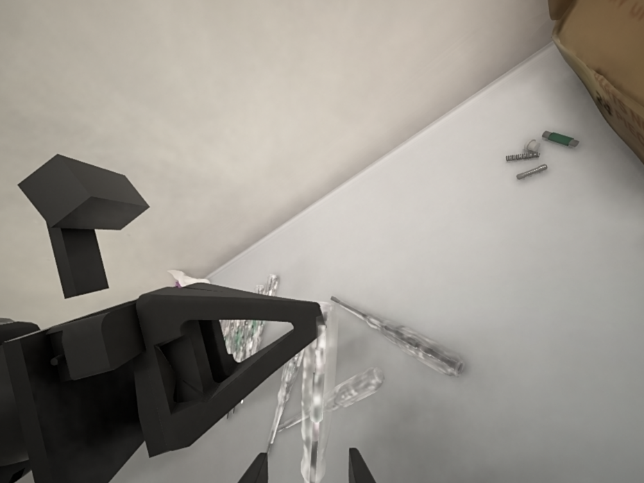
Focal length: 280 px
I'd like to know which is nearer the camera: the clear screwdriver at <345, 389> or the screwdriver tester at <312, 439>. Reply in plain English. That would be the screwdriver tester.
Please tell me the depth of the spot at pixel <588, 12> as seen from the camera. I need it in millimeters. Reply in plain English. Somewhere near 170 mm.
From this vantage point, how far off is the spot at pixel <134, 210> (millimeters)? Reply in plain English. Approximately 155 mm.
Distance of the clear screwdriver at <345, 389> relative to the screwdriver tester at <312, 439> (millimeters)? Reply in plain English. About 117 mm.
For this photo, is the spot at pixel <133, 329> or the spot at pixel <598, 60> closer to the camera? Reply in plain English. The spot at pixel <133, 329> is closest.
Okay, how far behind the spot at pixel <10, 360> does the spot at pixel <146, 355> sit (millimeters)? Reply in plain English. Around 24 mm deeper.
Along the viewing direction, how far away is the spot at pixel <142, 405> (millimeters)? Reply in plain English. I'd say 117 mm.
